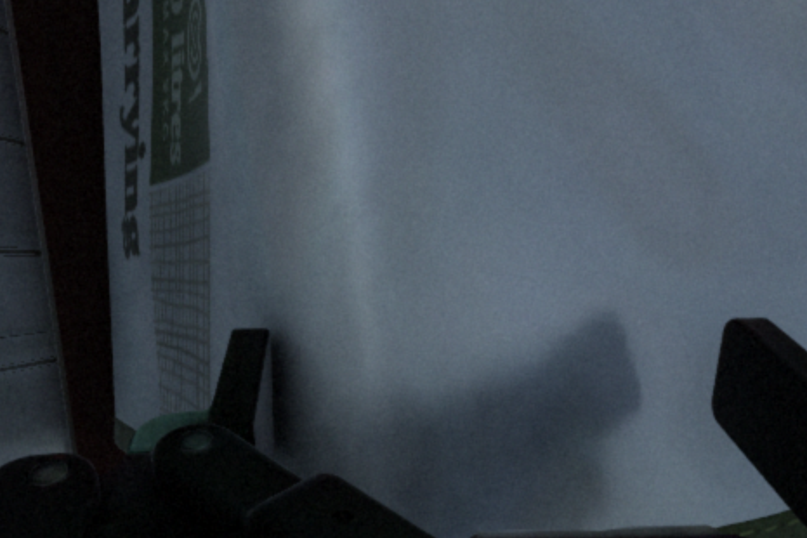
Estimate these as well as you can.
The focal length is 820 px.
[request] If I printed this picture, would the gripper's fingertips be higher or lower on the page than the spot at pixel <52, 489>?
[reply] Higher.
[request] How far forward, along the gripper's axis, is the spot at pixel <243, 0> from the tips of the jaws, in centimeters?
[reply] 0.9 cm.
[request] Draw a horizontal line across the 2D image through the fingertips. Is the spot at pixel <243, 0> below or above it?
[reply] Above.
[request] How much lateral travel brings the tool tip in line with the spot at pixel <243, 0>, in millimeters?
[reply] Left: 46 mm.
